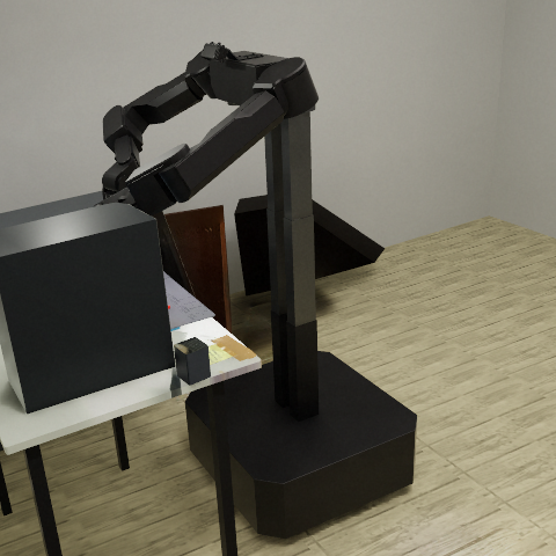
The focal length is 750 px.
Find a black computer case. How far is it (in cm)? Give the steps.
Pixel: (89, 298)
Edge pixels: (62, 214), (103, 389)
Apparent span = √((103 - 62)² + (389 - 214)²) = 180 px
Real span ≈ 38.8 cm
Depth = focal length · real span / apparent span = 750 · 38.8 / 180 = 161.7 cm
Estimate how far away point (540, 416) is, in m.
2.744
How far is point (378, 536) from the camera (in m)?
2.279
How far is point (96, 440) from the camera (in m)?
2.855
